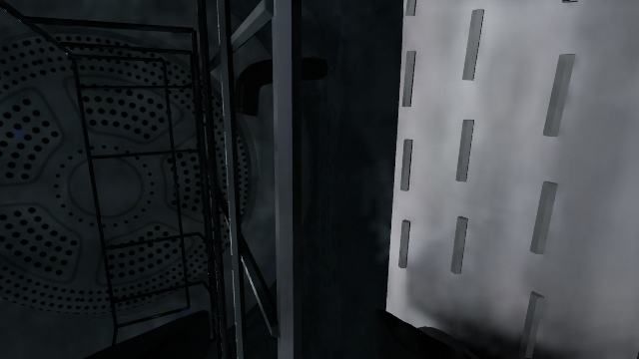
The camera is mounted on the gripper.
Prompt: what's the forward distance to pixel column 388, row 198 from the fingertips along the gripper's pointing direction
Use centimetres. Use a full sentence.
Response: Moving straight along its axis, the tool tip reaches the level of pixel column 388, row 198 after 25.7cm.

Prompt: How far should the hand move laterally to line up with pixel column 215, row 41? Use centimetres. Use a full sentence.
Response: With respect to the gripper tips, the lateral displacement of pixel column 215, row 41 is 13.3cm to the left.

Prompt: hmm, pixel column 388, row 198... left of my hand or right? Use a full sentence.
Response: The side of the gripper that pixel column 388, row 198 is on is the right.

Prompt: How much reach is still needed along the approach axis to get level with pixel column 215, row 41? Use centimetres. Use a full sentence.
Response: The forward offset of pixel column 215, row 41 from the gripper's fingertips along the gripper's pointing direction is 39.5cm.

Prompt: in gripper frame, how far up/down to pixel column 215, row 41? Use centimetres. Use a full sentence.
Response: The TCP, moving up or down in the end effector's frame to center on pixel column 215, row 41, needs to go 13.1cm up.

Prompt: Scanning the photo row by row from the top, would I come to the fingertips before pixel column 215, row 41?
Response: No.

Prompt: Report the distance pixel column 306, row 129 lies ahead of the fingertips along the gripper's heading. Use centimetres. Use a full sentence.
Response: The forward offset of pixel column 306, row 129 from the gripper's fingertips along the gripper's pointing direction is 42.0cm.

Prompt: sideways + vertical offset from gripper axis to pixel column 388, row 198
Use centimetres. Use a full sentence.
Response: The in-plane displacement from the gripper axis to pixel column 388, row 198 amounts to 7.8cm to the right and 4.7cm down.

